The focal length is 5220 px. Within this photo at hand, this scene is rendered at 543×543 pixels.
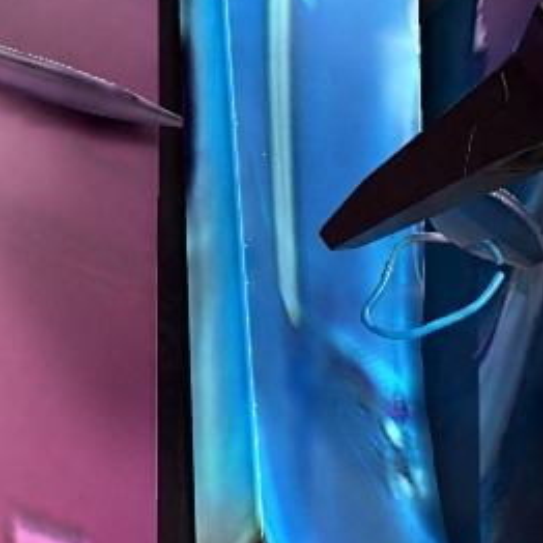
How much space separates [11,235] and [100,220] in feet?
0.075

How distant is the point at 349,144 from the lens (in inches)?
38.80

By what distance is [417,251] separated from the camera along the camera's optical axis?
3.218ft

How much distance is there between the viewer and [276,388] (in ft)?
3.019

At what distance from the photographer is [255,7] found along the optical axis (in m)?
0.987

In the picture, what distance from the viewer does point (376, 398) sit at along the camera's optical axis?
3.102 ft

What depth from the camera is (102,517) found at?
2.890ft

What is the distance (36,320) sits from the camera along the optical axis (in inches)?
35.40

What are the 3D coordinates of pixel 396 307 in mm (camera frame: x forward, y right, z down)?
(969, 23, 7)

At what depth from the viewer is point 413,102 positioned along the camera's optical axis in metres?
1.002

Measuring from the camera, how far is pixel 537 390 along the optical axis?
92.2 cm

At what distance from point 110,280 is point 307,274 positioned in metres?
0.052

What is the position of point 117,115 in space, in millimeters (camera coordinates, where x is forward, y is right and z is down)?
(939, -28, -28)

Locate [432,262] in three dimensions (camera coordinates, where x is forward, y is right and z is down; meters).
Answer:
(0.978, 0.030, -0.002)
